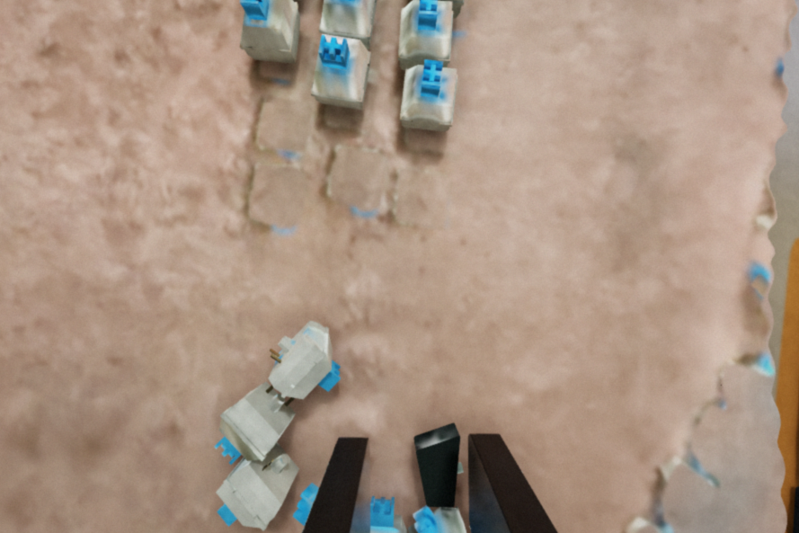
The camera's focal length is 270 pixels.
| the spot at (543, 250) lateral displacement relative to the gripper | Right 3.8 cm. |
| remaining stroke from the fingertips to the spot at (543, 250) | 1.9 cm. |
| measured fingertip distance to the spot at (271, 474) | 3.8 cm. |
| Wrist camera up/down from the gripper's centerline toward the spot at (543, 250) | Up. |
